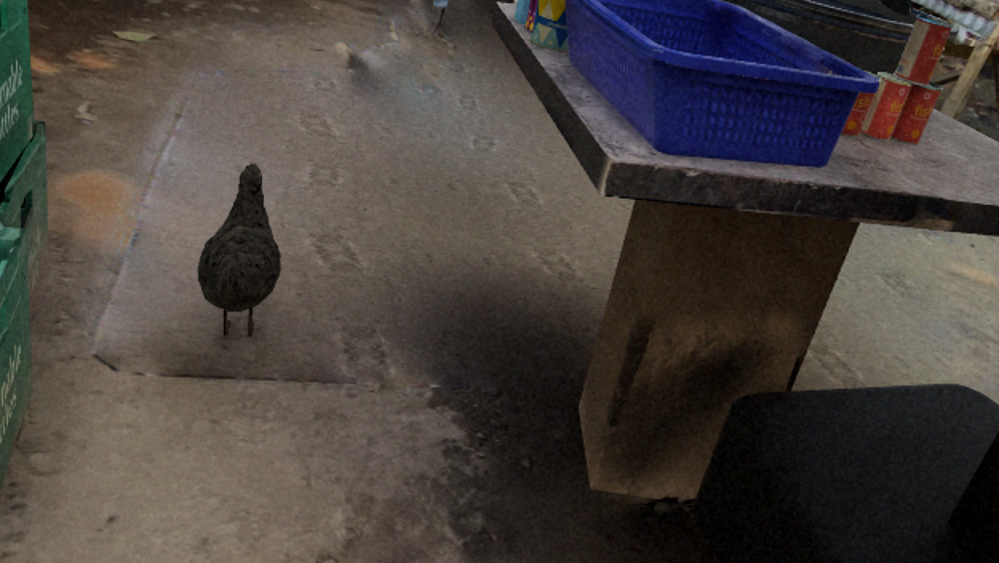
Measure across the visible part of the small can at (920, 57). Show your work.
Physical size: about 9.0 cm
Edges: (911, 82), (935, 19)
Size in pixels = sqrt((935 - 911)^2 + (82 - 19)^2) = 67 px
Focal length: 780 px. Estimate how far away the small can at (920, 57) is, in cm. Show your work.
Depth = focal length * physical size / size in pixels = 780 * 9.0 / 67 = 104.8 cm
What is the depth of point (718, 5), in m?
1.181
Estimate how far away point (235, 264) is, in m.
1.315
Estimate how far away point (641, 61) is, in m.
0.839
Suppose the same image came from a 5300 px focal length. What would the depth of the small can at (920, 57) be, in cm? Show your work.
Depth = focal length * physical size / size in pixels = 5300 * 9.0 / 67 = 711.9 cm
